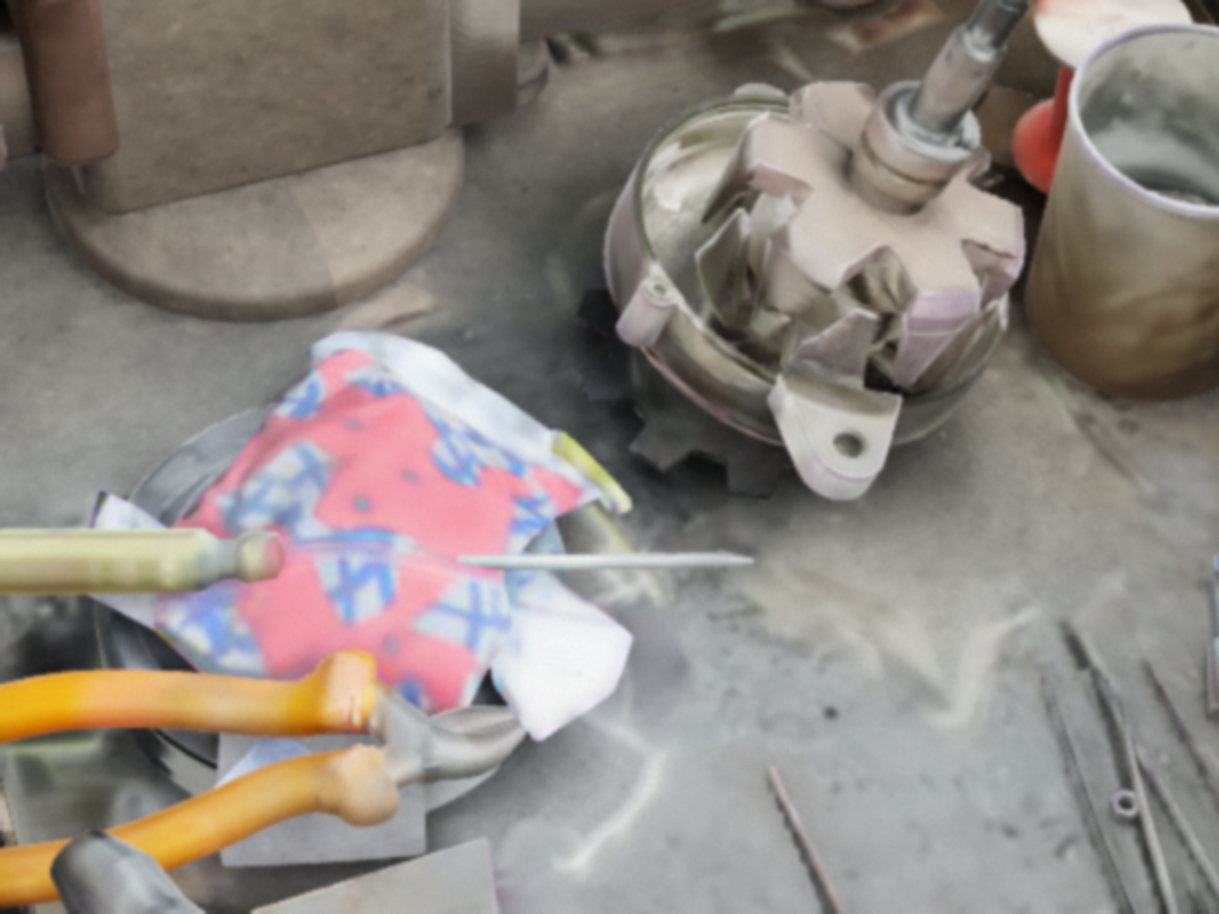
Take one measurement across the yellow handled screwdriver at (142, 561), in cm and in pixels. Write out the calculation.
Actual size: about 1.9 cm
Edge pixels: (142, 528), (142, 593)
Size in the image = 593 - 528 = 65 px
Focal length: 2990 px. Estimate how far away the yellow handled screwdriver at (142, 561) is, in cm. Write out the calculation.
Distance from the camera = focal length * actual size / size in the image = 2990 * 1.9 / 65 = 87.4 cm
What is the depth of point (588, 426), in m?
1.010
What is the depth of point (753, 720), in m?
0.940
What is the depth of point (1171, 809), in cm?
92.4
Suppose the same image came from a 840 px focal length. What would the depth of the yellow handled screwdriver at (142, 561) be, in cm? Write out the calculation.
Distance from the camera = focal length * actual size / size in the image = 840 * 1.9 / 65 = 24.6 cm
